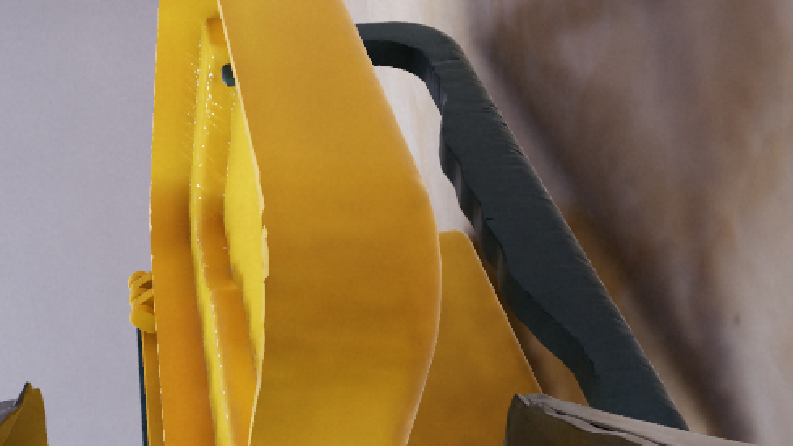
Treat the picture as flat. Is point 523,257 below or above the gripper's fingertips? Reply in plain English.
In the picture, point 523,257 is above the gripper's fingertips.
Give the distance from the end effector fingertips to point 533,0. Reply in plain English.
Roughly 171 mm.
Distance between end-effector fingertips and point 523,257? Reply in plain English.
About 124 mm straight-line.
